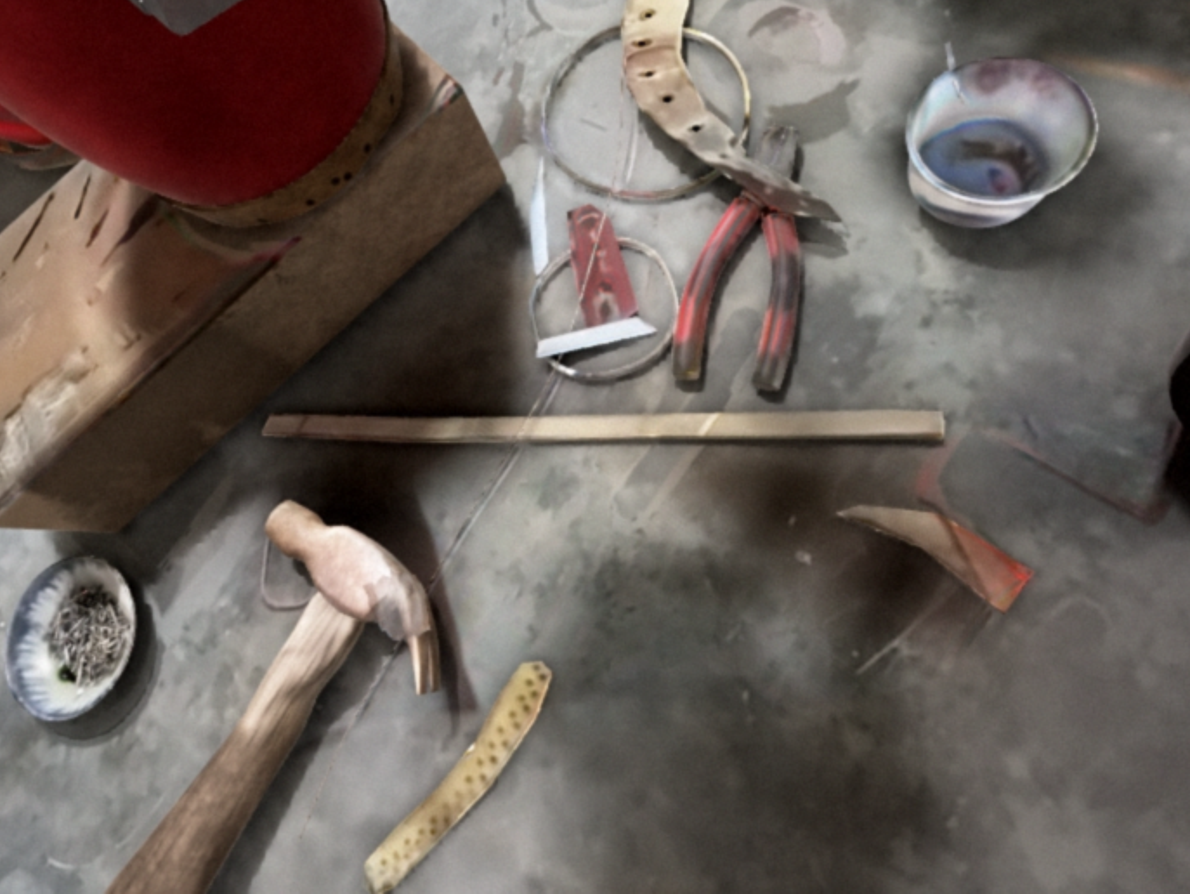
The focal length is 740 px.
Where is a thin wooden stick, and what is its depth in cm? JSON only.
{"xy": [906, 427], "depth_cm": 38.0}
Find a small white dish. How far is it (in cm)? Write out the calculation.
Location: (1008, 150)
Endpoints: (980, 226), (1016, 57)
Apparent size = sqrt((1016 - 980)^2 + (226 - 57)^2) = 173 px
True size ≈ 8.7 cm
Distance from the camera = focal length * true size / apparent size = 740 * 8.7 / 173 = 37.2 cm
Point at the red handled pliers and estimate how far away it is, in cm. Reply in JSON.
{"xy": [776, 223], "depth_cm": 42.0}
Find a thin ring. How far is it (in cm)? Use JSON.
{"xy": [581, 47], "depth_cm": 50.3}
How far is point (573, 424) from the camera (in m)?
0.427
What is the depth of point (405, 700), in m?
0.414
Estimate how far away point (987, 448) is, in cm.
37.4
